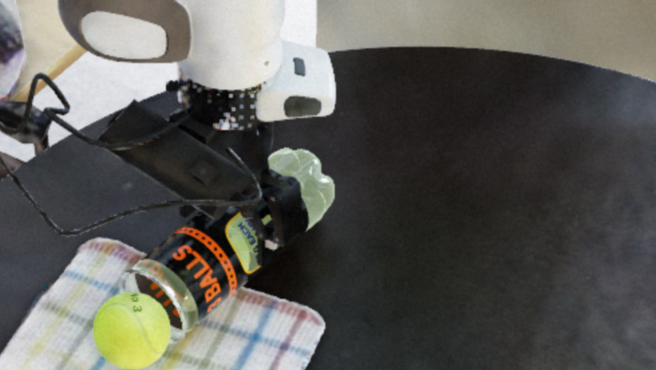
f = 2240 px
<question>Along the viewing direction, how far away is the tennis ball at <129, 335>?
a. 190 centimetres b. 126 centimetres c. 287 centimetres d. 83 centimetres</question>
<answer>a</answer>
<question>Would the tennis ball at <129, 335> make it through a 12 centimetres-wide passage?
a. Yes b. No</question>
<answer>a</answer>
